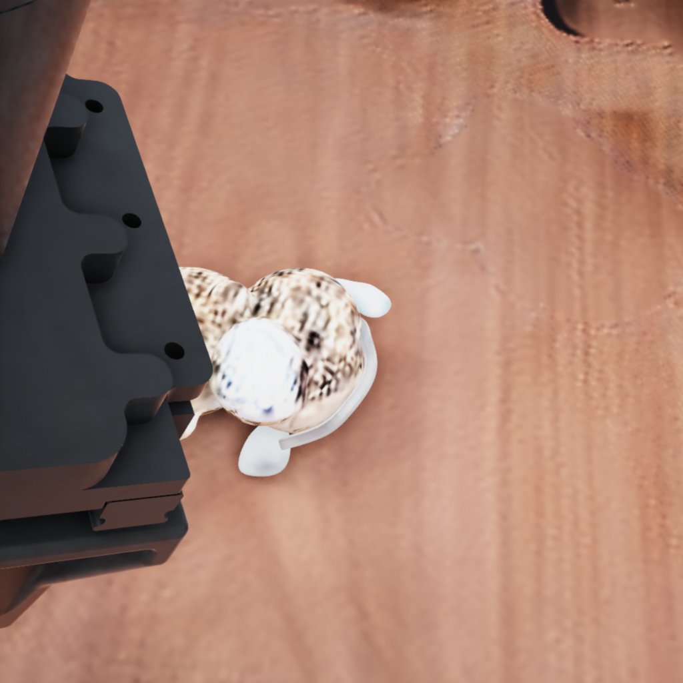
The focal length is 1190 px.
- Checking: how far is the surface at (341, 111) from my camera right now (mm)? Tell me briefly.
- 320 mm, roughly.
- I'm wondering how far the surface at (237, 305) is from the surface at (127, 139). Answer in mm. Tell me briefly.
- Somewhere around 95 mm.
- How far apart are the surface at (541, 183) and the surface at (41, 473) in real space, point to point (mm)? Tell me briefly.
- Roughly 217 mm in a straight line.
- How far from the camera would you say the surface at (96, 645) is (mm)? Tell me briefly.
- I'd say 245 mm.
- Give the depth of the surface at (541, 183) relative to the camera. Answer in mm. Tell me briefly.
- 311 mm.
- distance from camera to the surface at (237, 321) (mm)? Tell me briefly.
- Somewhere near 251 mm.
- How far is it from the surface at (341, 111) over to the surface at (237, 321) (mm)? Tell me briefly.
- Looks like 93 mm.
